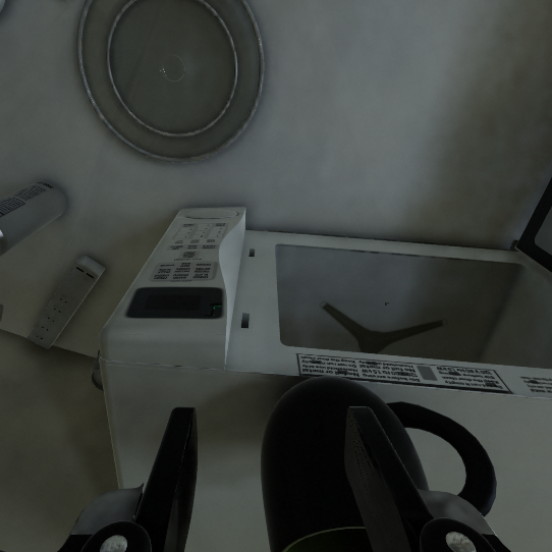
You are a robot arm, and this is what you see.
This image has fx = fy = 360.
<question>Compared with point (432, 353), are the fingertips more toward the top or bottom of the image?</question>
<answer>Bottom.</answer>
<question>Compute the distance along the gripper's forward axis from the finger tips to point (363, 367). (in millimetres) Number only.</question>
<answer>185</answer>
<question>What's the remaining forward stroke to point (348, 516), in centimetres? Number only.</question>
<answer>5.7</answer>
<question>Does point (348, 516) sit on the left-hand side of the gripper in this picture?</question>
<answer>No.</answer>
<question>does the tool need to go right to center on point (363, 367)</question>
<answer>Yes.</answer>
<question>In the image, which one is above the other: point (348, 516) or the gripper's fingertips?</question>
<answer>The gripper's fingertips.</answer>
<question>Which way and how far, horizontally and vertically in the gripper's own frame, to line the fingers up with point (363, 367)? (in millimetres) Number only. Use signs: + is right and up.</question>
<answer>[90, -67]</answer>
